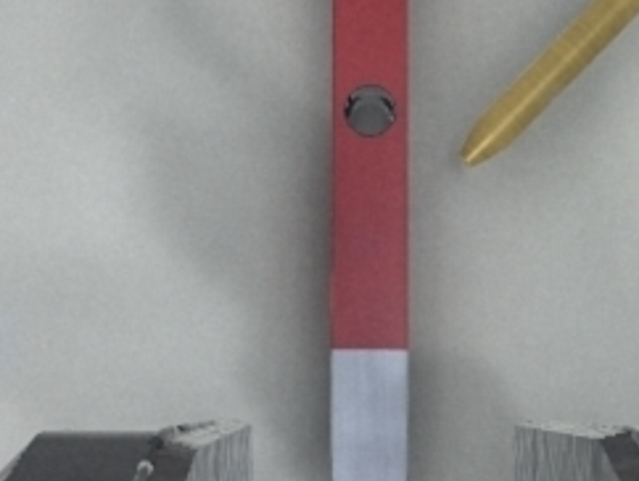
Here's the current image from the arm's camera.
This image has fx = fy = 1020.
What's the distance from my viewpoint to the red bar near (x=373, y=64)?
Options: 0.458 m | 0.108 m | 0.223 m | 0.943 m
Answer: 0.108 m
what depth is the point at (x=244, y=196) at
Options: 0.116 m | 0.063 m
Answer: 0.116 m
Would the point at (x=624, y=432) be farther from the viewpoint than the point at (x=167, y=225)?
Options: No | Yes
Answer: No
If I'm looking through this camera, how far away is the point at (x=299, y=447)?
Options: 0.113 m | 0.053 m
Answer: 0.113 m
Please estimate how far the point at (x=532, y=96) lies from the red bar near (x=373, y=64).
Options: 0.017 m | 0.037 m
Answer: 0.017 m
